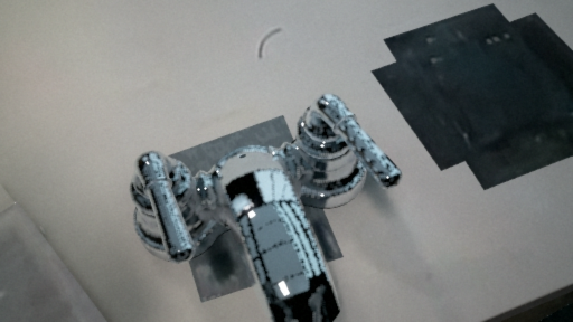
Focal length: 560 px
Prompt: Tell me which of the chrome faucet handle at x=166, y=187 and pixel x=31, y=162 is more distant from the lens.
Response: pixel x=31, y=162

Prompt: Does pixel x=534, y=154 sit beyond the 80 centimeters mark from the camera?
Response: nope

Prompt: What's the range from the camera to pixel x=340, y=149?
Response: approximately 32.8 centimeters

Prompt: Which has the larger depth value, pixel x=508, y=16 or pixel x=391, y=216?
Response: pixel x=508, y=16

Prompt: How far does the camera sit from pixel x=484, y=104?
Response: approximately 40.3 centimeters

Prompt: From the camera, how far is pixel x=431, y=189?
Response: approximately 36.9 centimeters

